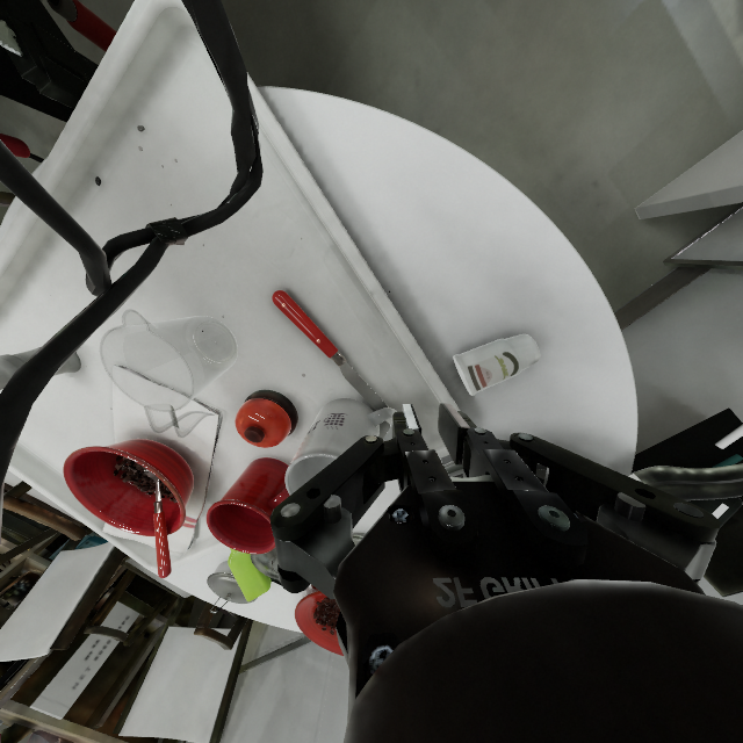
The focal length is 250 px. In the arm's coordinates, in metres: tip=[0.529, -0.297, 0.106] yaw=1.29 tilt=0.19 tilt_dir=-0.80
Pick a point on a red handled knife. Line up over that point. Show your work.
Red handled knife: at (305, 325)
Where the gripper would land: (417, 364)
Gap right in the image ≈ -0.116 m
Gap up in the image ≈ 0.036 m
Image right, in the arm's axes = (cos(yaw), sin(yaw)) = (cos(1.29), sin(1.29)) = (0.277, 0.961)
Image up, in the arm's axes = (-sin(yaw), cos(yaw)) = (-0.961, 0.277)
Move = gap right * image right + gap up * image up = -0.116 * (0.277, 0.961) + 0.036 * (-0.961, 0.277) = (-0.067, -0.102) m
New position = tip + move = (0.529, -0.297) + (-0.067, -0.102) = (0.462, -0.399) m
Length of the move = sqrt((-0.067)^2 + (-0.102)^2) = 0.122 m
Lined up to begin with (within 0.02 m)? 0.122 >= 0.02, so no
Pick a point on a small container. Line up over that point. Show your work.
Small container: at (488, 365)
Where the gripper would land: (417, 364)
Gap right in the image ≈ 0.064 m
Gap up in the image ≈ 0.005 m
Image right, in the arm's axes = (cos(yaw), sin(yaw)) = (cos(1.29), sin(1.29)) = (0.277, 0.961)
Image up, in the arm's axes = (-sin(yaw), cos(yaw)) = (-0.961, 0.277)
Move = gap right * image right + gap up * image up = 0.064 * (0.277, 0.961) + 0.005 * (-0.961, 0.277) = (0.013, 0.063) m
New position = tip + move = (0.529, -0.297) + (0.013, 0.063) = (0.542, -0.234) m
Length of the move = sqrt(0.013^2 + 0.063^2) = 0.064 m
Lined up to begin with (within 0.02 m)? 0.064 >= 0.02, so no
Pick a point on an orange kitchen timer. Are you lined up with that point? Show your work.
Orange kitchen timer: at (261, 422)
Where the gripper would land: (417, 364)
Gap right in the image ≈ -0.171 m
Gap up in the image ≈ -0.068 m
Image right, in the arm's axes = (cos(yaw), sin(yaw)) = (cos(1.29), sin(1.29)) = (0.277, 0.961)
Image up, in the arm's axes = (-sin(yaw), cos(yaw)) = (-0.961, 0.277)
Move = gap right * image right + gap up * image up = -0.171 * (0.277, 0.961) + (-0.068) * (-0.961, 0.277) = (0.018, -0.183) m
New position = tip + move = (0.529, -0.297) + (0.018, -0.183) = (0.547, -0.480) m
Length of the move = sqrt(0.018^2 + (-0.183)^2) = 0.184 m
Lined up (within 0.02 m)? 0.184 >= 0.02, so no
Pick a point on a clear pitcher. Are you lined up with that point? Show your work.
Clear pitcher: at (188, 361)
Where the gripper would land: (417, 364)
Gap right in the image ≈ -0.192 m
Gap up in the image ≈ 0.023 m
Image right, in the arm's axes = (cos(yaw), sin(yaw)) = (cos(1.29), sin(1.29)) = (0.277, 0.961)
Image up, in the arm's axes = (-sin(yaw), cos(yaw)) = (-0.961, 0.277)
Move = gap right * image right + gap up * image up = -0.192 * (0.277, 0.961) + 0.023 * (-0.961, 0.277) = (-0.075, -0.178) m
New position = tip + move = (0.529, -0.297) + (-0.075, -0.178) = (0.454, -0.475) m
Length of the move = sqrt((-0.075)^2 + (-0.178)^2) = 0.193 m
Lined up (within 0.02 m)? 0.193 >= 0.02, so no
